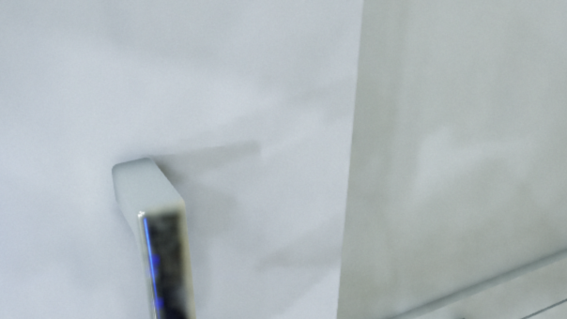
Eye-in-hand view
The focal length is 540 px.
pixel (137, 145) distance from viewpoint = 15.6 cm
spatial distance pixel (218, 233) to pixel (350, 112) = 6.3 cm
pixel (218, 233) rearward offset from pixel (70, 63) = 4.9 cm
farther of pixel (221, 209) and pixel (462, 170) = Pixel (462, 170)
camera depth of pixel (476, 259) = 47.6 cm
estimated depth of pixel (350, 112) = 19.4 cm
